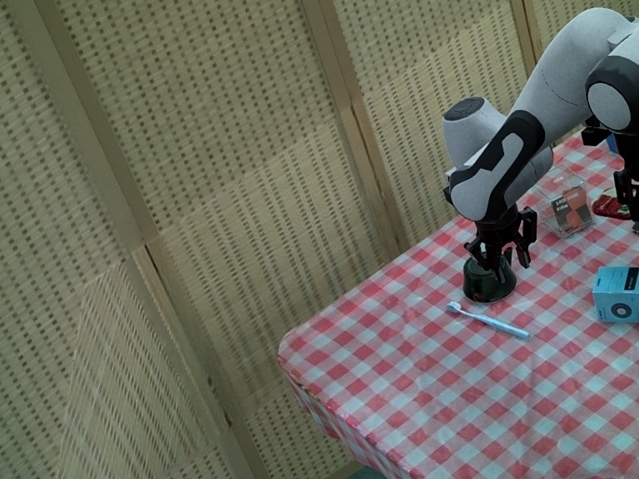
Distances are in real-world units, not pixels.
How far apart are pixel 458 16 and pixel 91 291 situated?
3.154ft

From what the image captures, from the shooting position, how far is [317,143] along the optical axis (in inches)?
108.81

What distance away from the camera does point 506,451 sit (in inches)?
85.01

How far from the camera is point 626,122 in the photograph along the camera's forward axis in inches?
65.49

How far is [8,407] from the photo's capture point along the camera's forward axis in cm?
257.3

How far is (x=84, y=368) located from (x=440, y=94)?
950 millimetres

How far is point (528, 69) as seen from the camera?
3.02 metres

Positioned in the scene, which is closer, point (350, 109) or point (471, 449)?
point (471, 449)

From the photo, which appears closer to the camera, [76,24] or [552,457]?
[552,457]

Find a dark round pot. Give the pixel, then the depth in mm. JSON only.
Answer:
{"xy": [484, 292], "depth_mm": 2438}

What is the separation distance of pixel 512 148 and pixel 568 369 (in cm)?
52.7

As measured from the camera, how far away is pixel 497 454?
7.082 ft

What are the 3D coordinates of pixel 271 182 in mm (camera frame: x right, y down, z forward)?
(-98, -116, 2741)

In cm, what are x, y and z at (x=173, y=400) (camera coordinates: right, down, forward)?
(-30.9, 34.1, 284.5)

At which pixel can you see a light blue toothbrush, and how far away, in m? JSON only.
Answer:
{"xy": [453, 308], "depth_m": 2.448}

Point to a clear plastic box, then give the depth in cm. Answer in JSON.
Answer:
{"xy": [573, 217], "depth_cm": 252.3}

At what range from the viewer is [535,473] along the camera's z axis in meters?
2.10

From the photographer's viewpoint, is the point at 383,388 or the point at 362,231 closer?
the point at 383,388

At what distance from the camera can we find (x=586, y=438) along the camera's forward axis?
2.13m

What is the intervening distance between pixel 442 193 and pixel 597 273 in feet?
2.35
